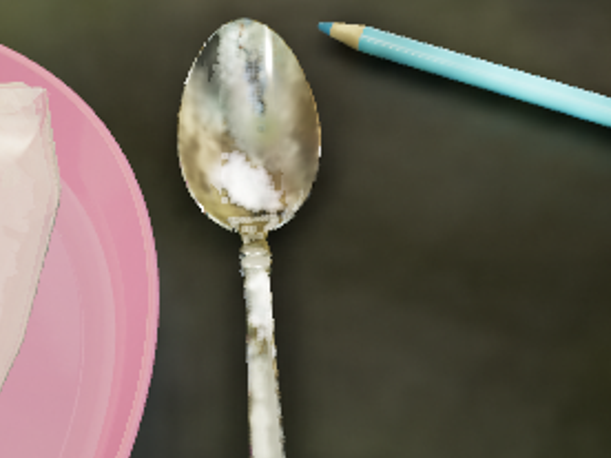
- closest to cam between the point at column 333, row 439 and the silver metal spoon near column 233, row 178?
- The point at column 333, row 439.
- Looking at this photo, would you say the point at column 435, row 224 is nearer to the camera than the point at column 145, row 45? True or false?
- true
- Work out which of the point at column 448, row 399 and the point at column 107, row 67 is closer to the camera.
- The point at column 448, row 399.
- In this photo, does the point at column 111, row 25 lie less than 100 mm from the point the shot was taken from? True or false?
- false
- In this picture, how far from the camera is the point at column 503, row 222, in millimeters?
- 165 mm.
- What is the direct line distance between the point at column 111, row 25 and the silver metal spoon near column 233, row 178, in millimeters?
- About 74 mm apart.
- I'm wondering how far the point at column 448, row 399 is from the point at column 145, row 45. (Unit: millimeters)
- Approximately 133 mm.
